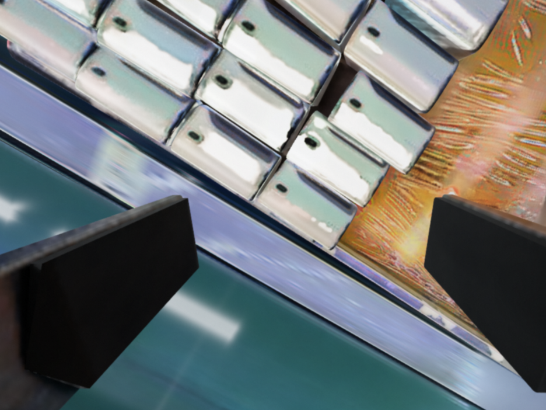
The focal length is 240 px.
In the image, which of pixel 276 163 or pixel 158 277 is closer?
pixel 158 277

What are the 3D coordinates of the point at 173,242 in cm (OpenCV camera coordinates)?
(-3.0, 1.3, 8.5)

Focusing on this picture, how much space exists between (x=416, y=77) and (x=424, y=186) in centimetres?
8.2

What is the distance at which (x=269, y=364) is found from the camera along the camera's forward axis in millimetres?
255

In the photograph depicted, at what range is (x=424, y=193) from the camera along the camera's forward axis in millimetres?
183

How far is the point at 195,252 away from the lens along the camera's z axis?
99 millimetres

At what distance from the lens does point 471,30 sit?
0.430 feet

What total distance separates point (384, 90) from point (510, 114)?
0.345ft

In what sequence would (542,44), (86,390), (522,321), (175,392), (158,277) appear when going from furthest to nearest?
(86,390), (175,392), (542,44), (158,277), (522,321)

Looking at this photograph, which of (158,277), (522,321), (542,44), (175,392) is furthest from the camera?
(175,392)

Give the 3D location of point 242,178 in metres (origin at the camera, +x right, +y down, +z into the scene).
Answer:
(-0.017, -0.017, 0.177)

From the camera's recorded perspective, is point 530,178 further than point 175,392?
No

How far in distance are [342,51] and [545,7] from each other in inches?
5.44

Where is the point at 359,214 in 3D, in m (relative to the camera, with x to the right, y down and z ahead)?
(0.076, 0.008, 0.198)

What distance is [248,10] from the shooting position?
158 millimetres

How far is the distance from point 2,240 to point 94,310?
31.5 centimetres

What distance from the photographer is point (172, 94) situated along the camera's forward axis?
0.595 ft

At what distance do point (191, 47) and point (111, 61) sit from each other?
5.4 cm

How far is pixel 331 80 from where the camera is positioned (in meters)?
0.18

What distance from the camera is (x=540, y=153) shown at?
0.524 feet

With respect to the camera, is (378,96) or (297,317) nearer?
(378,96)

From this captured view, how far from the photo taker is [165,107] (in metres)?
0.18

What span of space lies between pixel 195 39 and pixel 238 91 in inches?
1.61
